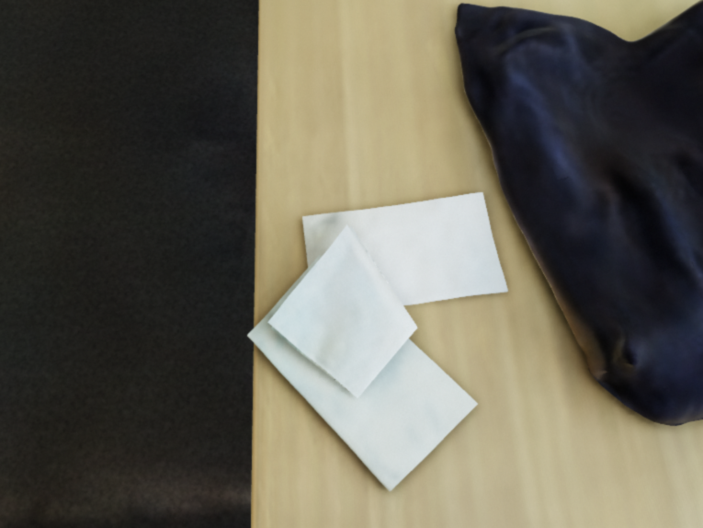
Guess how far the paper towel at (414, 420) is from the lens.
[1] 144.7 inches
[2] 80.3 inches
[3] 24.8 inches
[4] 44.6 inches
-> [3]
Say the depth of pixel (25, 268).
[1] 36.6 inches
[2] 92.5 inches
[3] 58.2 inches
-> [3]
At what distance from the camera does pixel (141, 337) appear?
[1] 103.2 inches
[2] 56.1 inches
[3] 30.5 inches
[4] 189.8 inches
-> [2]
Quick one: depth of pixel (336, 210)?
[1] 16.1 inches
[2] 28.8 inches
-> [2]
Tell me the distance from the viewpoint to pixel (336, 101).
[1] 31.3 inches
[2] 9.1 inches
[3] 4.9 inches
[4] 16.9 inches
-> [1]
